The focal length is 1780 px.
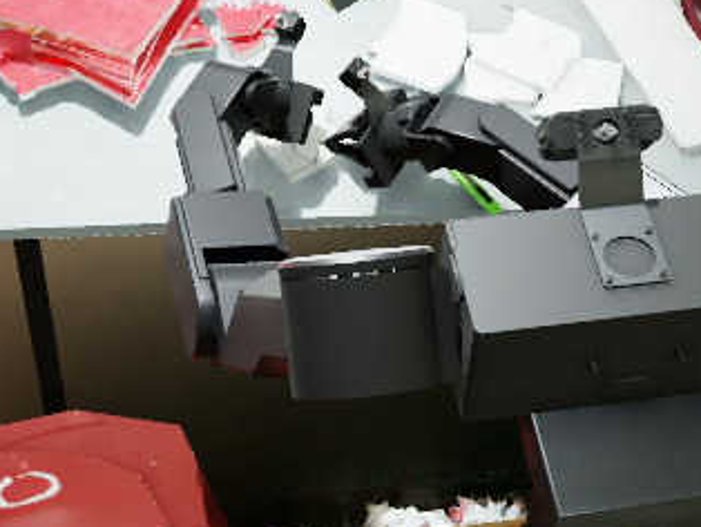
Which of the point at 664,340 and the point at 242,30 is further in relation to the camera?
the point at 242,30

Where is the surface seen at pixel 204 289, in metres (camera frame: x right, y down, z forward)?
(-0.136, 0.024, 1.668)

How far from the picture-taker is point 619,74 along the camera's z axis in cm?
214.4

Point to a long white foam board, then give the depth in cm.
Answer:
(699,94), 212.4 cm

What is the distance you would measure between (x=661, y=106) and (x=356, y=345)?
3.023 ft

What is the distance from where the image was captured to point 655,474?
1.353 meters

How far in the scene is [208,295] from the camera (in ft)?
5.458

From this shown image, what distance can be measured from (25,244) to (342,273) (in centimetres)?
91.0

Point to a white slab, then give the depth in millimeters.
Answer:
[492, 85], 2128 millimeters

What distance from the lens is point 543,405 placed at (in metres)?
1.378

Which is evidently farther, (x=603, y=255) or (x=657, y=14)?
(x=657, y=14)

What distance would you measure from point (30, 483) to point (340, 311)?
700mm

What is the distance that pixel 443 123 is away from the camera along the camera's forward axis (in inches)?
74.76

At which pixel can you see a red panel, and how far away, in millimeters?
[23, 512], 1866 millimeters

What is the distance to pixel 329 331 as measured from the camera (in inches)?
51.45

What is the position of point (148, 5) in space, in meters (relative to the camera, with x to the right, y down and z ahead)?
(-0.233, -0.298, 2.077)

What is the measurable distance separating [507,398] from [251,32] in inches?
36.05

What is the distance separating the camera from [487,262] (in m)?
1.330

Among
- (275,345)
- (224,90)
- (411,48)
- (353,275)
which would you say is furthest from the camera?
(411,48)

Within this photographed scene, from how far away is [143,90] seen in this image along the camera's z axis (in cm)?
205.7
